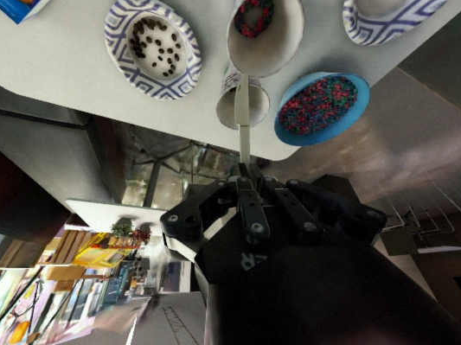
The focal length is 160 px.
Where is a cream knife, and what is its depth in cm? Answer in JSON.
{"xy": [239, 118], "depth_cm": 18.2}
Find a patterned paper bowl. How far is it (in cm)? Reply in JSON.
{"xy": [188, 80], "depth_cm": 31.3}
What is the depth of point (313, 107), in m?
0.359
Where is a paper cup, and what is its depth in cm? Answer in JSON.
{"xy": [289, 22], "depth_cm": 20.4}
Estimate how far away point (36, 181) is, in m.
1.163
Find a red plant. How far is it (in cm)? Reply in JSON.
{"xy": [145, 231], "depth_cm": 120.6}
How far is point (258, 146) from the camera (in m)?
0.509
